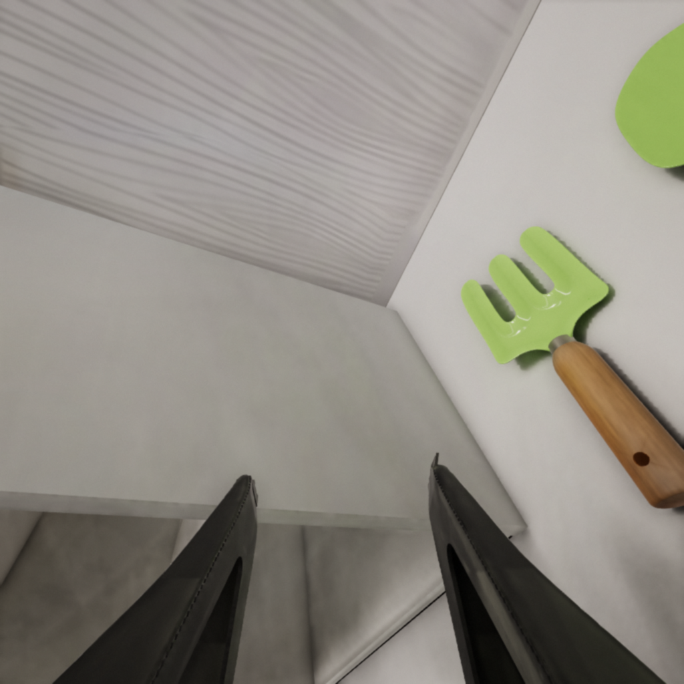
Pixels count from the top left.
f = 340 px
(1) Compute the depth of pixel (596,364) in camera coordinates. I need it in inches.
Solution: 7
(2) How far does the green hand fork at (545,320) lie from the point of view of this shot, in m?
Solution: 0.21
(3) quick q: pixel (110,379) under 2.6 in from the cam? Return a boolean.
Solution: False
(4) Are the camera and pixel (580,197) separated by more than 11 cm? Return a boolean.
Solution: True
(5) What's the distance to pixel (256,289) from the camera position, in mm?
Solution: 302
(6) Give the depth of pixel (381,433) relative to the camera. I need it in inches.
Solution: 8
